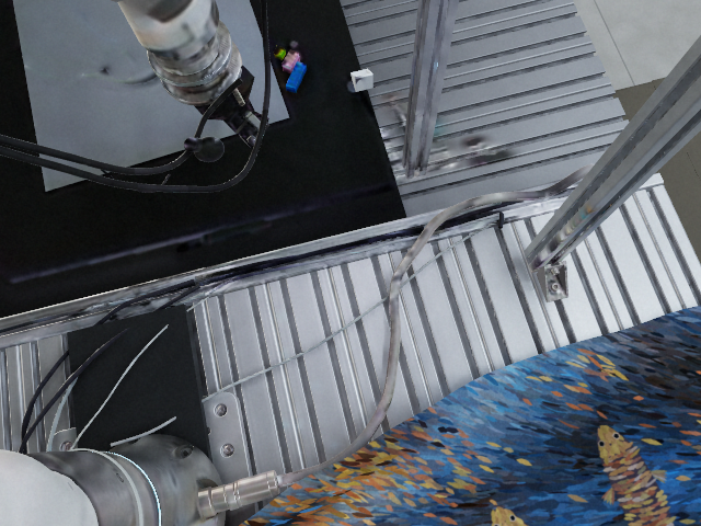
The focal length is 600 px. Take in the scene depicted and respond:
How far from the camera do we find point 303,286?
2.478 feet

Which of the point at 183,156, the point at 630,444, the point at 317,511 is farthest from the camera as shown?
the point at 630,444

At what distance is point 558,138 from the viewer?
920mm

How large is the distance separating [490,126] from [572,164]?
136mm

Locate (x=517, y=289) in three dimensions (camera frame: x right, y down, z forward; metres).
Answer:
(0.208, 0.033, 0.758)

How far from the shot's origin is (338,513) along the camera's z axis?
0.65m

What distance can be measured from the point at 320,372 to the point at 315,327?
55mm

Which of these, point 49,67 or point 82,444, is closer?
point 82,444

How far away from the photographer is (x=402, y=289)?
750 millimetres

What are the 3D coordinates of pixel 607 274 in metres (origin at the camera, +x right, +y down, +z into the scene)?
(0.314, 0.014, 0.748)

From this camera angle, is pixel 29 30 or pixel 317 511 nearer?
pixel 317 511

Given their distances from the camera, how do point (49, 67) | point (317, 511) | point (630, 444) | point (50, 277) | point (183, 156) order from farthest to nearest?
point (49, 67)
point (50, 277)
point (630, 444)
point (317, 511)
point (183, 156)

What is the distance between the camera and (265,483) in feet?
2.04

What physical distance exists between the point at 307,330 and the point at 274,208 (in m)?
0.24

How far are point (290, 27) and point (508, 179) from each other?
1.437ft

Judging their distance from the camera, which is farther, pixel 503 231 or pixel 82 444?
pixel 503 231

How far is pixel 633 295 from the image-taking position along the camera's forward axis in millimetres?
739

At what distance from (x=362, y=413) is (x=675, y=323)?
1.261ft

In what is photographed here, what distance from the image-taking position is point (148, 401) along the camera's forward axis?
0.69 metres

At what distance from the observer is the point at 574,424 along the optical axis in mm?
691

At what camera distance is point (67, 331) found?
748 millimetres

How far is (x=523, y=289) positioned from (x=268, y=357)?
322 mm

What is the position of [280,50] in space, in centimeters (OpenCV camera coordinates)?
(-11.2, -34.2, 96.7)
